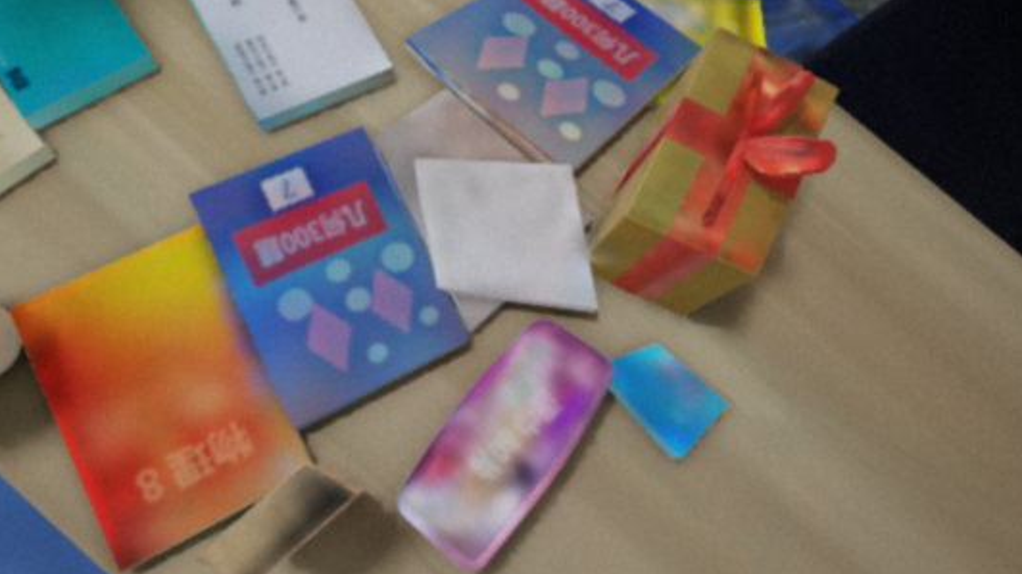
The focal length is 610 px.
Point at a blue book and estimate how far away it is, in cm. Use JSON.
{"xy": [364, 277], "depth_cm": 53.0}
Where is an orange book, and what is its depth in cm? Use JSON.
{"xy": [194, 446], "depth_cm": 48.7}
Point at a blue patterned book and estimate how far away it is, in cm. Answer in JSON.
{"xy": [611, 58], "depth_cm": 61.4}
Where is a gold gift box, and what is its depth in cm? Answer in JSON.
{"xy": [707, 141], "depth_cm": 48.9}
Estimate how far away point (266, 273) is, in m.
0.520
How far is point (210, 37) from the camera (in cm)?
58.3
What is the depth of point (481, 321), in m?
0.546
